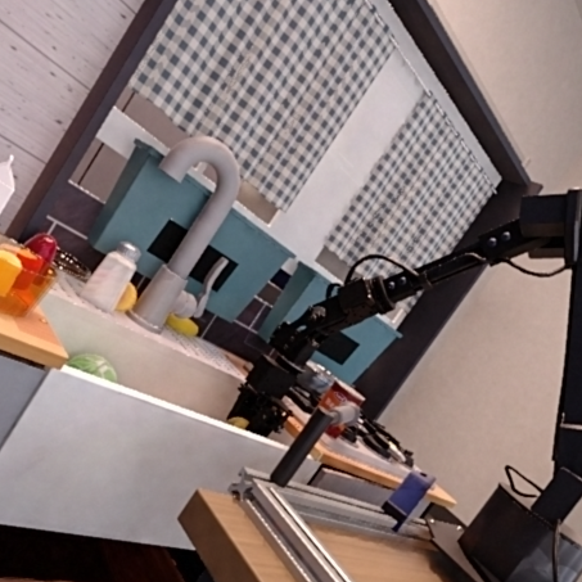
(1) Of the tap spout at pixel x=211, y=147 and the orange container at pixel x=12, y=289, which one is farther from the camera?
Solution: the tap spout
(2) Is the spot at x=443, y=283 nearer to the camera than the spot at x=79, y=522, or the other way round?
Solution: the spot at x=79, y=522
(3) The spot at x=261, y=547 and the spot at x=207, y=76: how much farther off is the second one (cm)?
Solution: approx. 37.2 centimetres
